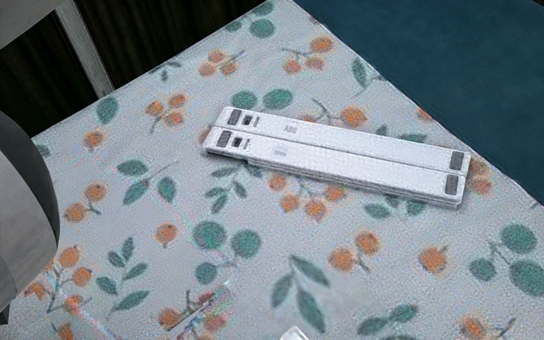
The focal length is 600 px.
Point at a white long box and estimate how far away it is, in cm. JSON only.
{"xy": [272, 147], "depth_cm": 62.1}
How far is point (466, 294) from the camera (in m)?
0.520
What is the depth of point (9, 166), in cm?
24.2
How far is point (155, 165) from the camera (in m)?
0.644
